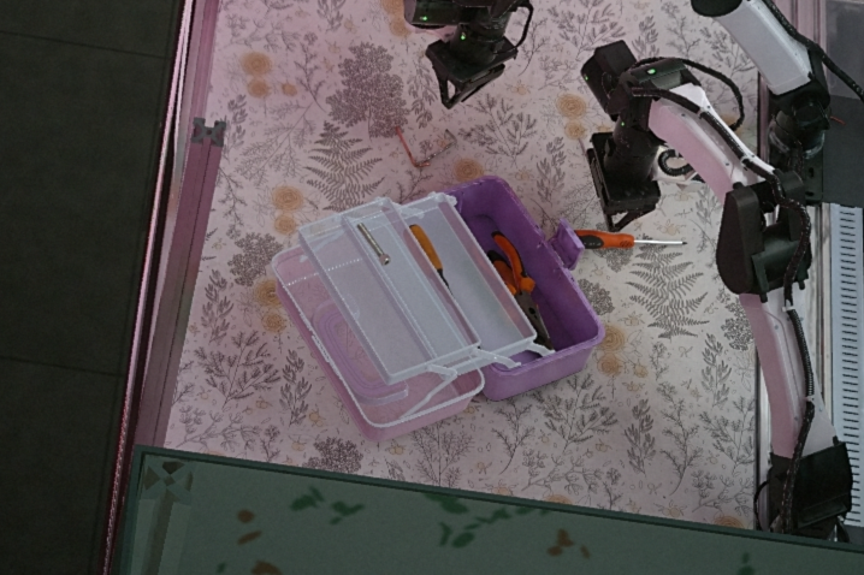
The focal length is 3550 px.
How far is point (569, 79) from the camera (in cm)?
451.9
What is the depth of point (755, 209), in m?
3.945
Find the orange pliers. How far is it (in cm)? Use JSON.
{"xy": [515, 261], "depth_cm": 426.8}
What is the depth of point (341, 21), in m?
4.519
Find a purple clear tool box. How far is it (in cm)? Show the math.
Pixel: (419, 344)
Opposite edges: (306, 344), (584, 248)
Size in pixels = √((584 − 306)² + (344 − 248)²) = 294 px
Physical size ≈ 36.0 cm
Distance from the camera = focal length × physical size / size in pixels = 3550 × 36.0 / 294 = 434.7 cm
